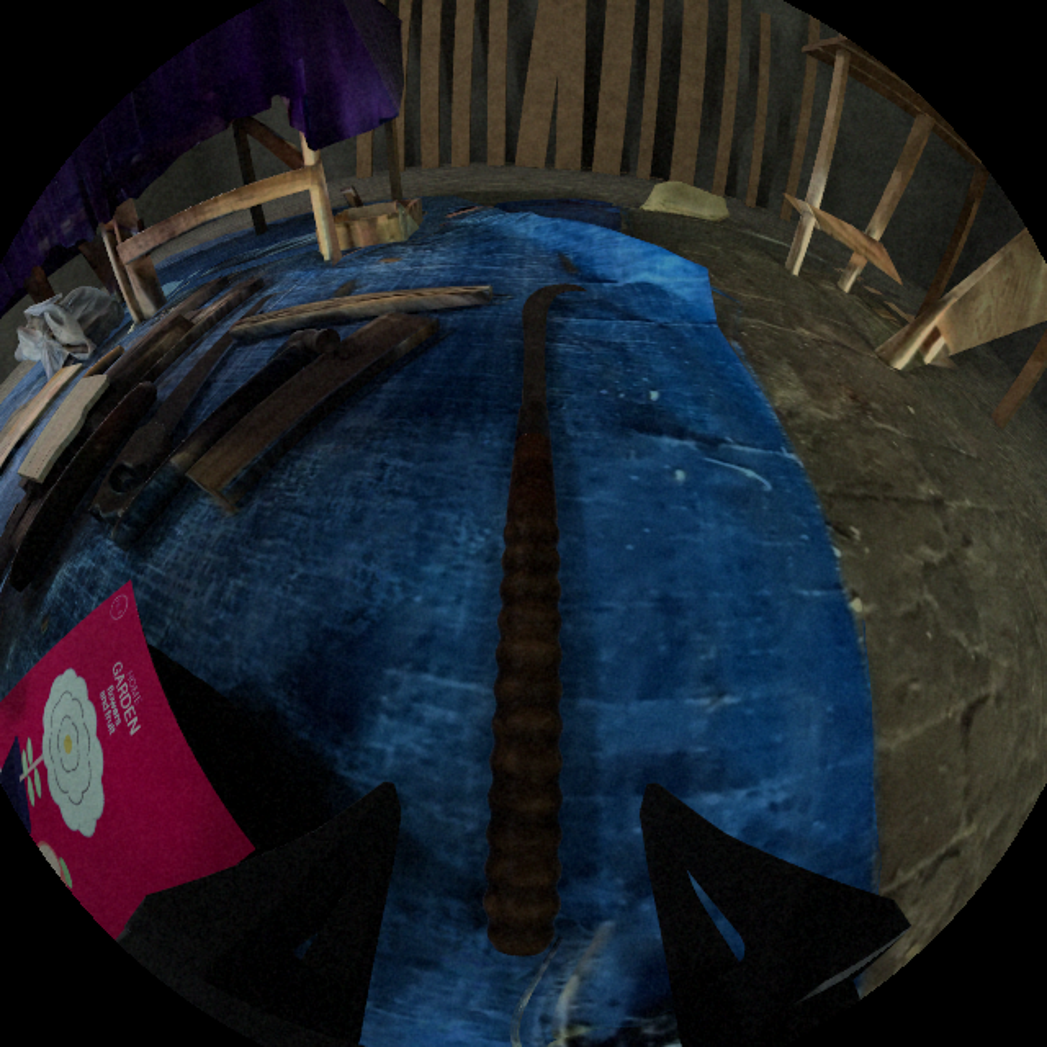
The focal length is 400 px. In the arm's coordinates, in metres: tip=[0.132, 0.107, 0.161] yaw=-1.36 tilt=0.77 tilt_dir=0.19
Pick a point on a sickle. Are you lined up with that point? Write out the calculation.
Sickle: at (534, 756)
Going straight down, the gripper lands at: (518, 790)
Error right in the image ≈ 0.006 m
Error up in the image ≈ 0.016 m
Image right, in the arm's axes = (cos(yaw), sin(yaw)) = (cos(-1.36), sin(-1.36)) = (0.209, -0.978)
Image up, in the arm's axes = (-sin(yaw), cos(yaw)) = (0.978, 0.209)
Move = error right × image right + error up × image up = 0.006 × (0.209, -0.978) + 0.016 × (0.978, 0.209) = (0.017, -0.003) m
Goal = tip + move = (0.132, 0.107) + (0.017, -0.003) = (0.149, 0.104) m
Distance to move = √(0.017² + (-0.003)²) = 0.017 m
Lined up (within 0.02 m)? 0.017 < 0.02, so yes
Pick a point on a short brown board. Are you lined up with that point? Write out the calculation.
Short brown board: at (336, 373)
Going straight down, the gripper lands at: (518, 790)
Error right in the image ≈ -0.175 m
Error up in the image ≈ 0.321 m
Image right, in the arm's axes = (cos(yaw), sin(yaw)) = (cos(-1.36), sin(-1.36)) = (0.209, -0.978)
Image up, in the arm's axes = (-sin(yaw), cos(yaw)) = (0.978, 0.209)
Move = error right × image right + error up × image up = -0.175 × (0.209, -0.978) + 0.321 × (0.978, 0.209) = (0.277, 0.238) m
Goal = tip + move = (0.132, 0.107) + (0.277, 0.238) = (0.409, 0.345) m
Distance to move = √(0.277² + 0.238²) = 0.365 m
Lined up (within 0.02 m)? 0.365 ≥ 0.02, so no
